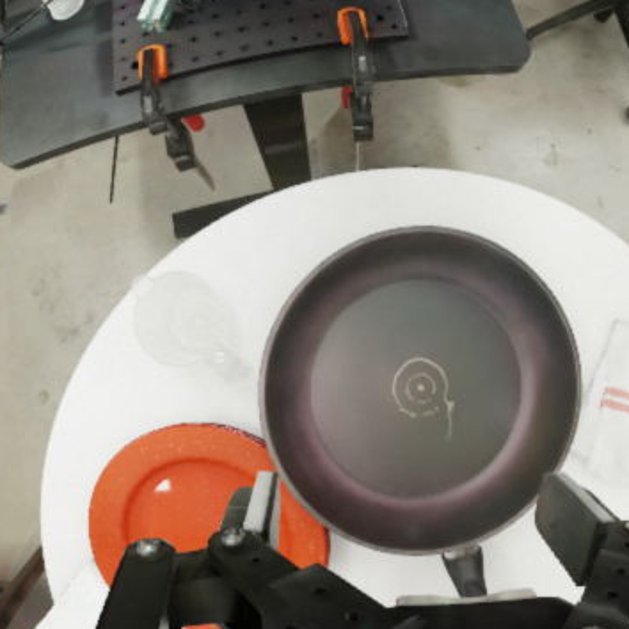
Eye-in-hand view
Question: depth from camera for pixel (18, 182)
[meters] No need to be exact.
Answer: ~1.28m

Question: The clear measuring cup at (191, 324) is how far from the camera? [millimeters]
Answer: ~505mm

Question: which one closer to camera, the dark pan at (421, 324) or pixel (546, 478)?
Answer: pixel (546, 478)

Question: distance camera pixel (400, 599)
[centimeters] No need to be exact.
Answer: ~9cm

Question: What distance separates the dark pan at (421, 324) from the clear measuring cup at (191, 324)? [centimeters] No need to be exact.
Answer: ~24cm

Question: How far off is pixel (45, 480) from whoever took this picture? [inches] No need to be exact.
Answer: ~20in

